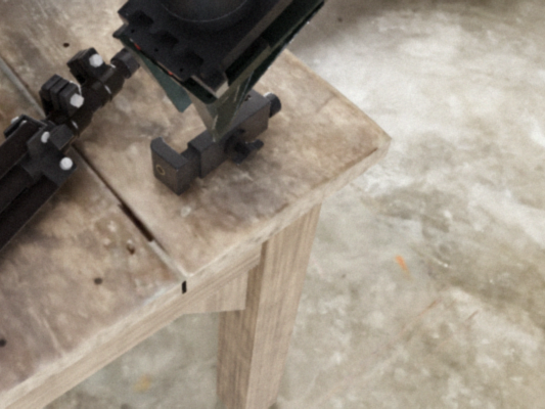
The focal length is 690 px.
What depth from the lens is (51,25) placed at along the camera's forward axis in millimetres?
587

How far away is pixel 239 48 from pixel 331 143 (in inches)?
6.65

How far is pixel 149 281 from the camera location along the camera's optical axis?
0.449 meters

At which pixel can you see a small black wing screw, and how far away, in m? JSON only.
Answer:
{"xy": [245, 152], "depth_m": 0.491}

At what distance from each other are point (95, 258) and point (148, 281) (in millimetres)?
40

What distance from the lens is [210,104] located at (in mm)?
380

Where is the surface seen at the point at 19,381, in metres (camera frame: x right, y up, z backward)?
(-0.147, -0.104, -0.402)

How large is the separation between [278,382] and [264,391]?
0.028 metres

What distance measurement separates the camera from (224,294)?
62.3 cm

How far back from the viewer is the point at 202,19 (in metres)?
0.363

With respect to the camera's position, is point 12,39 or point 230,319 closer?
point 12,39

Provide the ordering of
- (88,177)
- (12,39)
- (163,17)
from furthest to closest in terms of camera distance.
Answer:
(12,39), (88,177), (163,17)

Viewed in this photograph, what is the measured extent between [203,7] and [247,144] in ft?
0.502

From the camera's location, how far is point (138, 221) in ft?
1.563

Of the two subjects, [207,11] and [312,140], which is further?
[312,140]

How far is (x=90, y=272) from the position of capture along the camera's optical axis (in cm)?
45.0

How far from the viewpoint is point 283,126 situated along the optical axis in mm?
532

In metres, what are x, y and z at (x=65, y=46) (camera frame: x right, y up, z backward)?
(-0.171, 0.131, -0.572)
